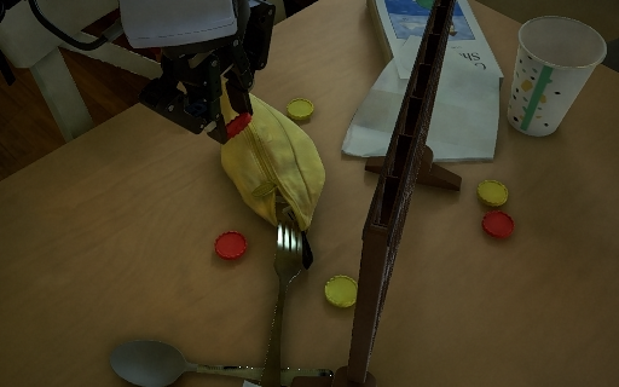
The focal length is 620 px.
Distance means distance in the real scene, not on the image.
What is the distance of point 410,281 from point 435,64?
245 mm

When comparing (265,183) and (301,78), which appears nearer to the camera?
(265,183)

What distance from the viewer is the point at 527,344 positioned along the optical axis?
1.804ft

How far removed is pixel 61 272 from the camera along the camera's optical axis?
596mm

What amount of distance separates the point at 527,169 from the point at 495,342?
218mm

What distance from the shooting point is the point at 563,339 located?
1.814ft

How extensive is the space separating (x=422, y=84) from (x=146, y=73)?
0.498 metres

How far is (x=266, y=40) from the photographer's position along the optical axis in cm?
51.5

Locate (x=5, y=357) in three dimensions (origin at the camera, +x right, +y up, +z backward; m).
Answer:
(-0.266, -0.143, -0.541)

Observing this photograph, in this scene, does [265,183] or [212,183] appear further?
[212,183]

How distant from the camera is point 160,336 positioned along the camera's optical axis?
0.554 metres

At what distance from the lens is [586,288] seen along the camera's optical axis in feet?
1.922

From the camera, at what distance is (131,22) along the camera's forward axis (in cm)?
34.4

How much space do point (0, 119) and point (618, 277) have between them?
1720 mm

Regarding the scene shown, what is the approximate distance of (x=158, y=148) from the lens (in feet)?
2.297

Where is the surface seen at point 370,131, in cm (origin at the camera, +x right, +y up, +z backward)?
(7.0, 7.2, -71.4)
